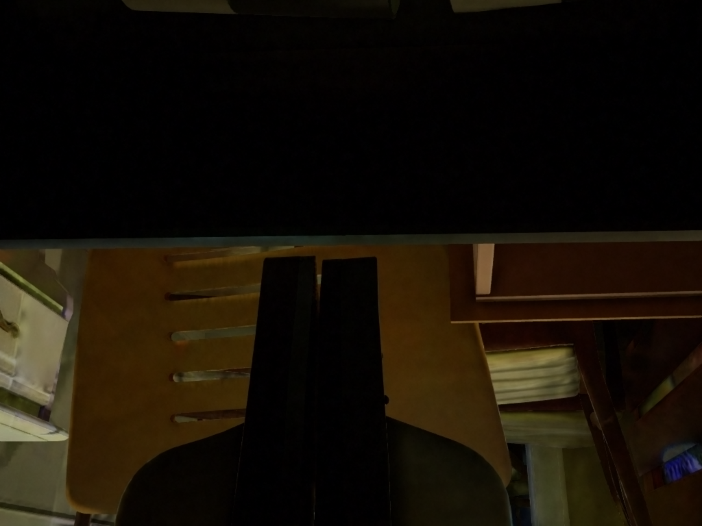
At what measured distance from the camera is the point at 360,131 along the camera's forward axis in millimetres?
151

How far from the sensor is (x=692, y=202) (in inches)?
5.36

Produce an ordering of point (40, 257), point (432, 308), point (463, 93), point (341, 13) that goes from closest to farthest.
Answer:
point (341, 13) → point (463, 93) → point (432, 308) → point (40, 257)

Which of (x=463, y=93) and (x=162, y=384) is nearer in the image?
(x=463, y=93)

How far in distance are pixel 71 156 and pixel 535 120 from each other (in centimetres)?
9.7

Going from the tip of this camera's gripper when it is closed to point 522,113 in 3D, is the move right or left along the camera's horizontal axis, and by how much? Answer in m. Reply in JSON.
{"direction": "right", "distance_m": 0.040}

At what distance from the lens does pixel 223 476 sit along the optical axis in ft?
0.236

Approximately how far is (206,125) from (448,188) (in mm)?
54

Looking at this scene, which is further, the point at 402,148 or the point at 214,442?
the point at 402,148

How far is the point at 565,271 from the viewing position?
0.448 metres

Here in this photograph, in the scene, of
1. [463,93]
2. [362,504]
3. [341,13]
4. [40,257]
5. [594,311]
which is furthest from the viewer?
[40,257]

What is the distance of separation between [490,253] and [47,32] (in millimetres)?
281

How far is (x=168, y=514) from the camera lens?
0.069 m

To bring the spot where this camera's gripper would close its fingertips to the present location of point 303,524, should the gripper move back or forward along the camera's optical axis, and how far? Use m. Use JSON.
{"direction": "back", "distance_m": 0.026}

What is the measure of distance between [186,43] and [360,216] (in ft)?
0.193

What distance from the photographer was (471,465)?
0.240 feet

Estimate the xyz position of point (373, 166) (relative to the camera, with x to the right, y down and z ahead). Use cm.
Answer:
(0.4, -2.0, 14.6)

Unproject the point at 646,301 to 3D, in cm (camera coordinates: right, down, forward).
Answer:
(18.1, 2.3, 44.2)

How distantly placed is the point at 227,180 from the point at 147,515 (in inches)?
3.44

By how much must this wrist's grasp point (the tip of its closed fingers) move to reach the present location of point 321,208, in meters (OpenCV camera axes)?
(-0.001, -0.016, 0.042)

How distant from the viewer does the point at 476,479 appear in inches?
2.84

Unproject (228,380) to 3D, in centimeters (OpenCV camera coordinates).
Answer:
(-12.1, 11.7, 71.8)

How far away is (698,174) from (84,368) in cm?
69.4

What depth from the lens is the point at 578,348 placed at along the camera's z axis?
1.431m

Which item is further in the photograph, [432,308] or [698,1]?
[432,308]

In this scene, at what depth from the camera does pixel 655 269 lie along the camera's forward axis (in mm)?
441

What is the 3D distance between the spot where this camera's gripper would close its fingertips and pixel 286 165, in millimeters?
56
